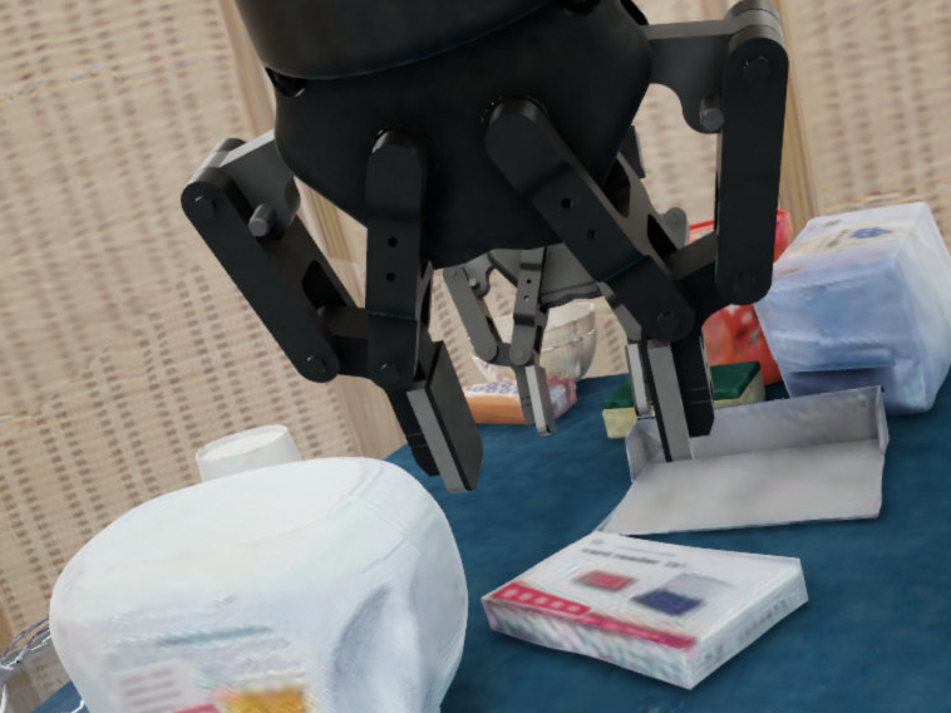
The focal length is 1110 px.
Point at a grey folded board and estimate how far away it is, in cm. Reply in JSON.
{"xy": [816, 457], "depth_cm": 68.0}
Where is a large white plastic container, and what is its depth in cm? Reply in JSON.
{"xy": [345, 621], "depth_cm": 41.4}
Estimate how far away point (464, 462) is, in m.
0.299
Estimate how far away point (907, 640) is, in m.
0.466
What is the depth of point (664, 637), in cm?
47.8
